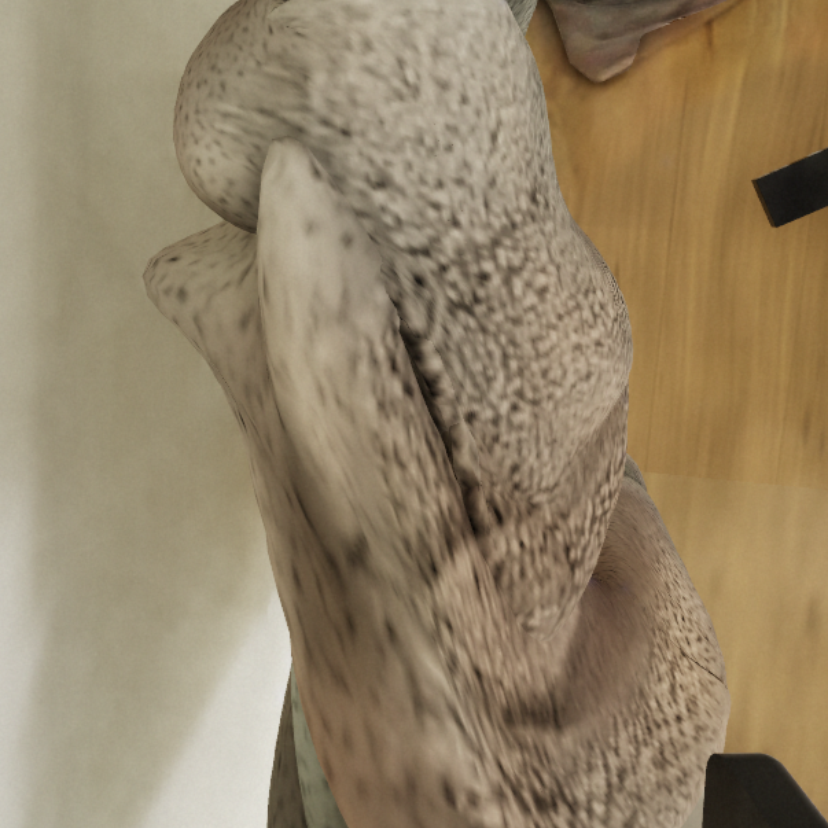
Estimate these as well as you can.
* **alignment offset from the gripper's centerline to the brown towel at pixel (518, 658) (centimeters; count right and down as positive):** (3, 0)
* **pixel (95, 485) distance from fingertips (centimeters):** 14
* **the brown towel at pixel (518, 658) distance from viewpoint (centimeters):** 13
